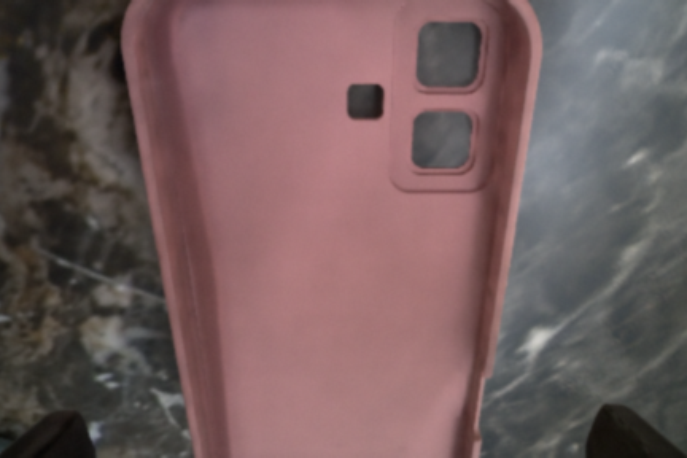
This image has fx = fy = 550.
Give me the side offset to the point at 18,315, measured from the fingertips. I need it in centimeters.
left 7.9 cm

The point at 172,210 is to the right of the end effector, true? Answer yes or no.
no

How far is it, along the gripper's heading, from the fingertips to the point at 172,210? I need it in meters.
0.038 m

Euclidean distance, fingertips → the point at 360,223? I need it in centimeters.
4.5 cm

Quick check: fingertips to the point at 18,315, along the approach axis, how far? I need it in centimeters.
3.9 cm

